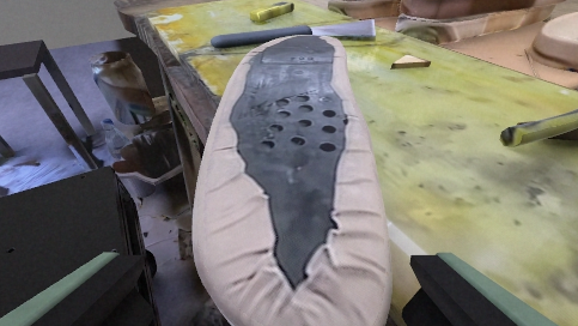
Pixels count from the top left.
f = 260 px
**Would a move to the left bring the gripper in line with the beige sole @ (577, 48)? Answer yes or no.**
No.

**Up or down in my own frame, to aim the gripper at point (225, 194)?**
Up.

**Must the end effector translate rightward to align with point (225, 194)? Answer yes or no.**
No.

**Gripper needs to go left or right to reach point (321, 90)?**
Right.

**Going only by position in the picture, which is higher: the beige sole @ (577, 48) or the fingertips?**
The beige sole @ (577, 48).

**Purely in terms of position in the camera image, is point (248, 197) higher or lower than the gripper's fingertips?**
Higher.

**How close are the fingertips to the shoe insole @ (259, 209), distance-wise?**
0.8 inches.

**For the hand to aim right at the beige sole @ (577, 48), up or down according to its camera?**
Up.

